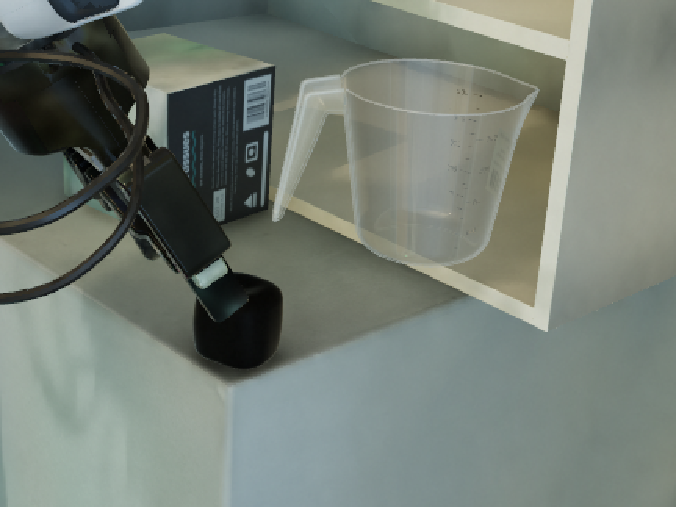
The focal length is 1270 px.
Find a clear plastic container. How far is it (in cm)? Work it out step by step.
Position in the image: (434, 157)
Edges: (294, 116), (503, 185)
Apparent size = sqrt((503 - 294)^2 + (185 - 116)^2) = 220 px
Physical size: about 15.2 cm
Depth = focal length * physical size / apparent size = 1270 * 15.2 / 220 = 87.7 cm
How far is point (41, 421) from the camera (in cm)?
94.1
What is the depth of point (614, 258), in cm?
89.1
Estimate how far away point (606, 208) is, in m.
0.86
